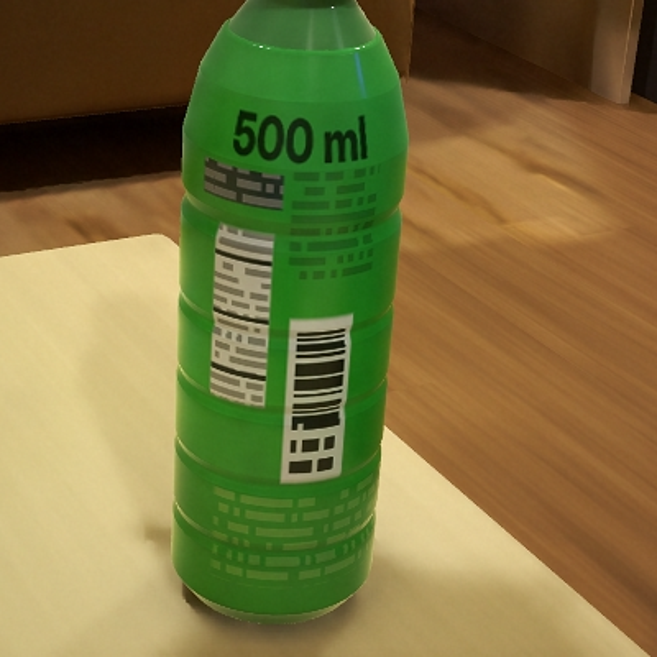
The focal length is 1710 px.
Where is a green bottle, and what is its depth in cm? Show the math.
Pixel: (270, 381)
Edge pixels: (177, 308), (394, 314)
Size in the image = √((394 − 177)² + (314 − 308)²) = 217 px
Physical size ≈ 6.1 cm
Distance from the camera = focal length × physical size ÷ size in the image = 1710 × 6.1 ÷ 217 = 48.1 cm
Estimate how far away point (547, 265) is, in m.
1.91
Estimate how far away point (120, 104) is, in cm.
200.4
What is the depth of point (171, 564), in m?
0.54
